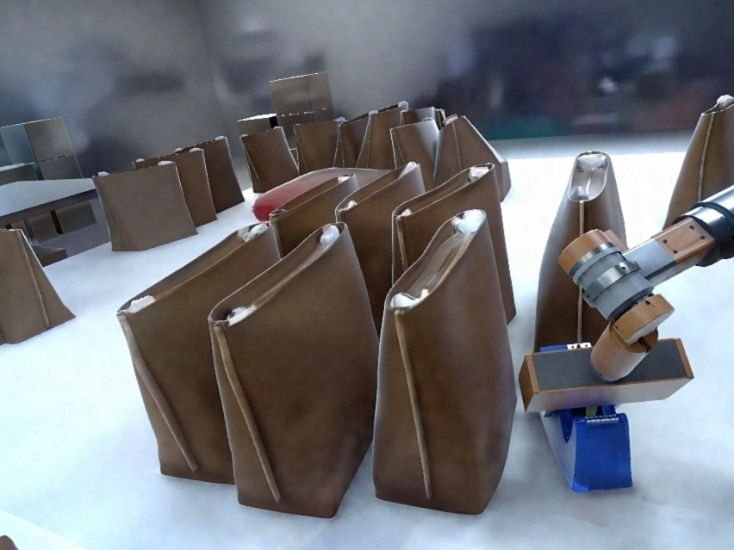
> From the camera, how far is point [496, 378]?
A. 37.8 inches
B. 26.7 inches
B
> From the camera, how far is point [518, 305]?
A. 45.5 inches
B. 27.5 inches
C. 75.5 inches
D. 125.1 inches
A
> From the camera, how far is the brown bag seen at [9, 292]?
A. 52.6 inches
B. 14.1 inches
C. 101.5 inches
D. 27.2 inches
A
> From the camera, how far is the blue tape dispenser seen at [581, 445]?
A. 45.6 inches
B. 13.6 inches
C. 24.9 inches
C
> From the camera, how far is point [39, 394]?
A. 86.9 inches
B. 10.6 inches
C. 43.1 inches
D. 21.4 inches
C
